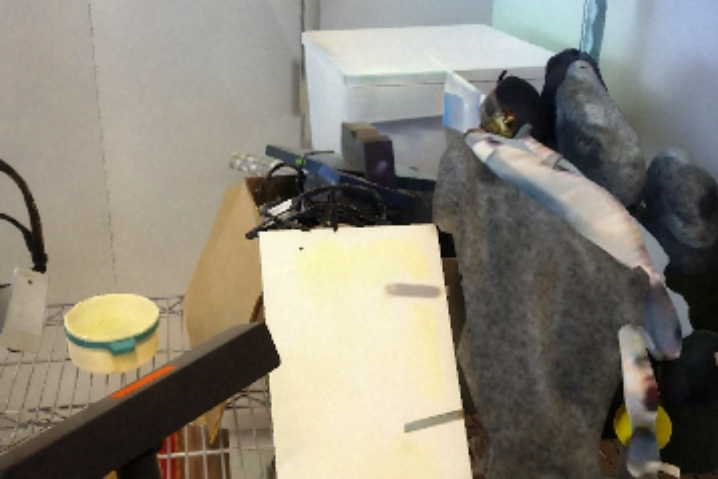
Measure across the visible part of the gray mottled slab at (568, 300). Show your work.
Physical size ≈ 18.0 cm
Opposite edges: (466, 318), (649, 287)
Size in pixels = √((649 − 466)² + (318 − 287)²) = 186 px
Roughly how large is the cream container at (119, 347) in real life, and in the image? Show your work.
Physical size ≈ 11.9 cm
Opposite edges: (66, 334), (158, 334)
Size in pixels = 158 − 66 = 92 px
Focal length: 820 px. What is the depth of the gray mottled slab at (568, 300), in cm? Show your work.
Distance = focal length × physical size ÷ size in pixels = 820 × 18.0 ÷ 186 = 79.4 cm
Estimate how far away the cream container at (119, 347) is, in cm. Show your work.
Distance = focal length × physical size ÷ size in pixels = 820 × 11.9 ÷ 92 = 106.1 cm
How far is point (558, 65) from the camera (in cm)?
104.5
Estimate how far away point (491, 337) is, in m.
0.839
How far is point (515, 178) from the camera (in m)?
0.880
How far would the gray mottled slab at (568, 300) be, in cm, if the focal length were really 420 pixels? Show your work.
Distance = focal length × physical size ÷ size in pixels = 420 × 18.0 ÷ 186 = 40.6 cm
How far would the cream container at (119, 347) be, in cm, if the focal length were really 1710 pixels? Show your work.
Distance = focal length × physical size ÷ size in pixels = 1710 × 11.9 ÷ 92 = 221.2 cm
